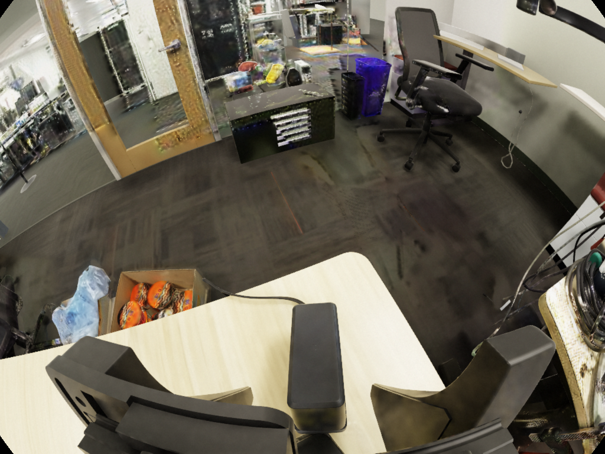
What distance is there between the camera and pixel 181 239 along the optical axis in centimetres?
135.4

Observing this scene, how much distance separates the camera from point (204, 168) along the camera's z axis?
1.75m

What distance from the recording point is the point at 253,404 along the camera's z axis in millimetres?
168

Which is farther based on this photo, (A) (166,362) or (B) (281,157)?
(B) (281,157)

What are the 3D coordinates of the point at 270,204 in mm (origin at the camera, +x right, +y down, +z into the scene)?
(-188, -130, 1471)

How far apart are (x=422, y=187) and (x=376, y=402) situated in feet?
5.24

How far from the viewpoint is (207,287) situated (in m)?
1.11

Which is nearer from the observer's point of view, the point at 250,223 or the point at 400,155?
the point at 250,223

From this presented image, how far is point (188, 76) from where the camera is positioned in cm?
148.2

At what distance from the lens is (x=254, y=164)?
5.664 feet

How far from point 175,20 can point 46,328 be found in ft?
7.29

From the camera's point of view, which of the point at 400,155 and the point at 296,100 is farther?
the point at 400,155

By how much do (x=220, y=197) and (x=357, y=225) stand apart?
2.837ft

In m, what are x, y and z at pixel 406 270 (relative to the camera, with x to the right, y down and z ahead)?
(0.507, 0.211, 1.150)

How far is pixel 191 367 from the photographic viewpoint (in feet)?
0.61

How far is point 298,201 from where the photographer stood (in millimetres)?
1470

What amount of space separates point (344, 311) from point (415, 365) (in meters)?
0.08
